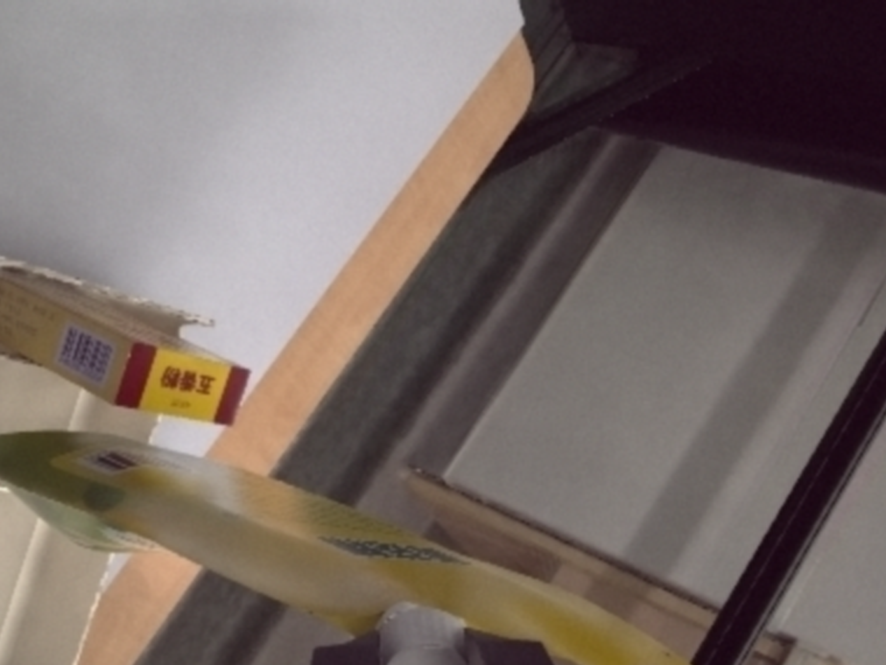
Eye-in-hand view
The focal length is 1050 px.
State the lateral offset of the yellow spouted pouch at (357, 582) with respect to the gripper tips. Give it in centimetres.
1.4 cm to the left

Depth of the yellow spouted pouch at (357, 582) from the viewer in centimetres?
approximately 25.4 cm

